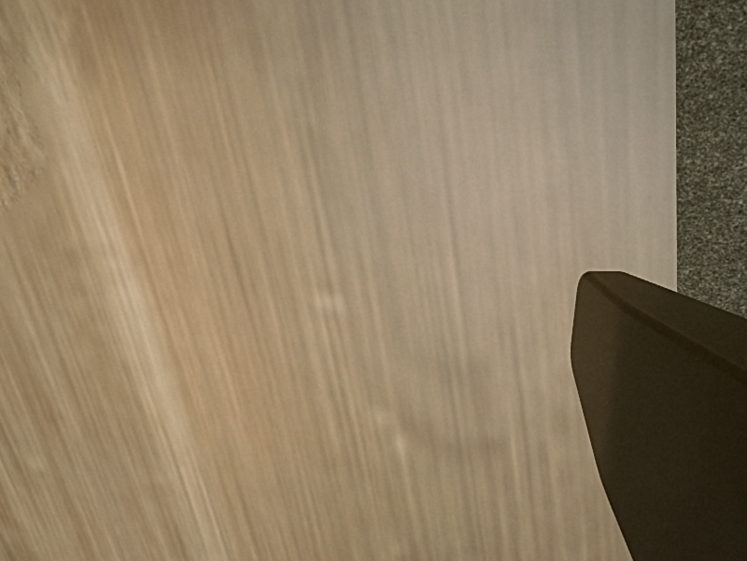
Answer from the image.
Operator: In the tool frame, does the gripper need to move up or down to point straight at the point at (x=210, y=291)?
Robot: It's down.
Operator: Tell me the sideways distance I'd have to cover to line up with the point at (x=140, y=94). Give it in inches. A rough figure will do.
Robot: 1 in to the left, roughly.
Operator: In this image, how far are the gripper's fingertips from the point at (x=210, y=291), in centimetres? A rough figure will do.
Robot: Close to 13 cm.
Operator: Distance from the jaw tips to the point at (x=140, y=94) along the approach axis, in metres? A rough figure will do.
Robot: Something like 0.11 m.
